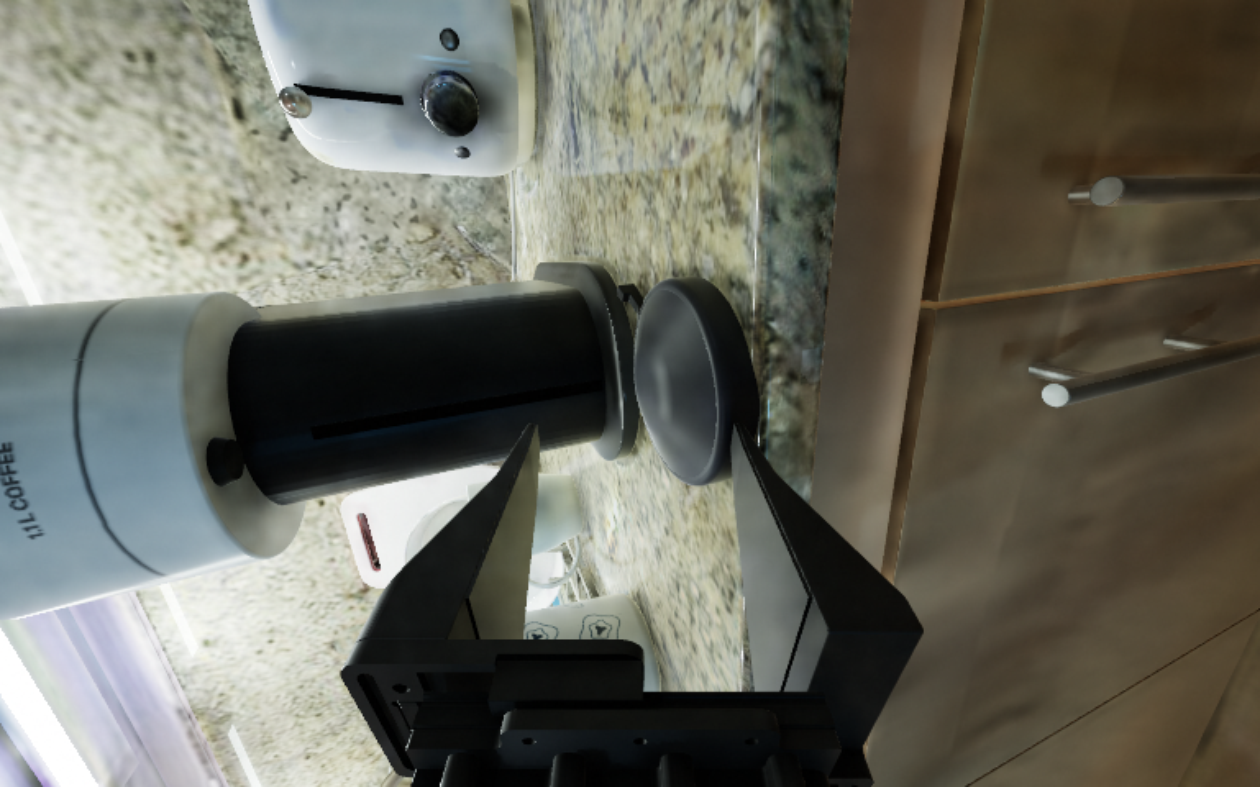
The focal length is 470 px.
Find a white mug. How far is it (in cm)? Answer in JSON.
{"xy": [552, 495], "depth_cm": 50.1}
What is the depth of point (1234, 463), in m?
0.405
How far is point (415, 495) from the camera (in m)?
0.706
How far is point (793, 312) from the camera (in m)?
0.158
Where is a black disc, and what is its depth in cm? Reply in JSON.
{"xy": [694, 394], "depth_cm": 17.3}
